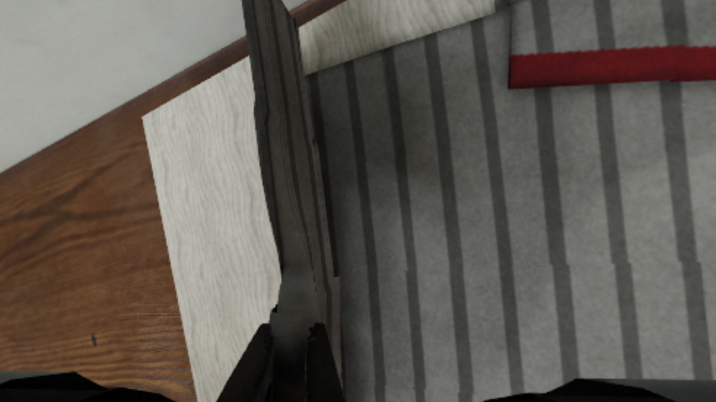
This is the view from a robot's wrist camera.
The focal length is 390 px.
| the board near x=391, y=9 forward separation from fingertips along the gripper's pointing direction | 20.9 cm |
| lateral move to align with the board near x=391, y=9 | 5.4 cm right |
